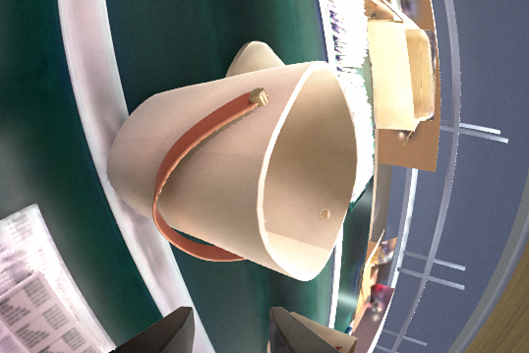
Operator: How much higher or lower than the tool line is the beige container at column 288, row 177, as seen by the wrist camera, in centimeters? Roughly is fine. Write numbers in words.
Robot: up: four centimetres
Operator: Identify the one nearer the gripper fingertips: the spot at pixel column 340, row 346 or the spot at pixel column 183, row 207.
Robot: the spot at pixel column 183, row 207
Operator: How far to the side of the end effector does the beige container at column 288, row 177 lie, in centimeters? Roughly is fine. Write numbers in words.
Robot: right: four centimetres
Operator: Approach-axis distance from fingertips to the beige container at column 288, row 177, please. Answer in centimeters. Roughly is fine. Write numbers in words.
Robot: thirteen centimetres
